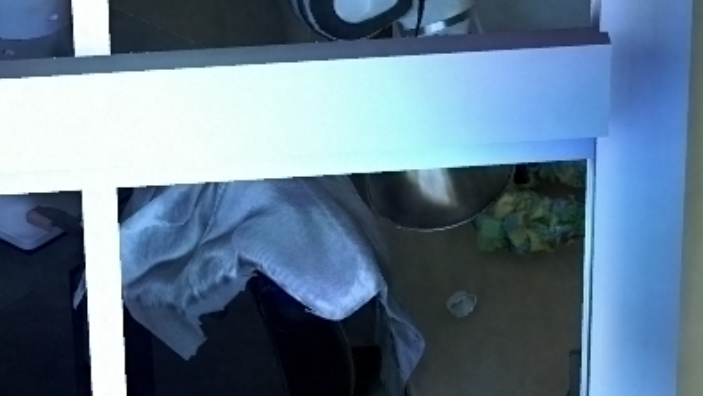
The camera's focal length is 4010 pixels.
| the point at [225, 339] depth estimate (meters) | 5.61 |
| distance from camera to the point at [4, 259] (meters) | 4.44 |
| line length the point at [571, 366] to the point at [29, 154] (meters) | 1.24 |
